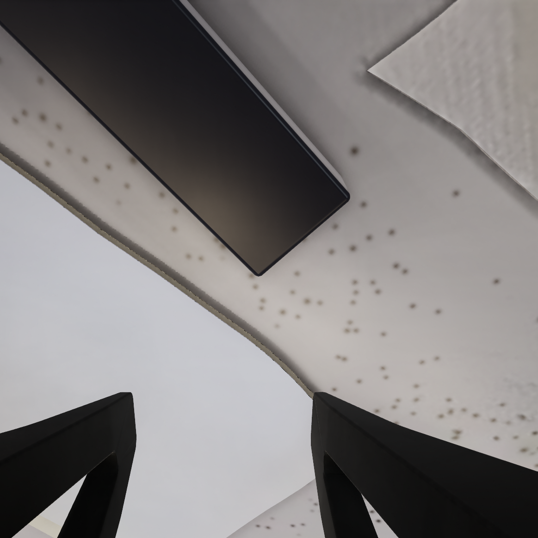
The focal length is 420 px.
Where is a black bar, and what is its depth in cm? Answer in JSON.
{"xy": [222, 132], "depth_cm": 10.5}
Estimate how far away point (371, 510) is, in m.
0.20
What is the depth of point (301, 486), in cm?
18.6
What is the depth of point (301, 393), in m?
0.16
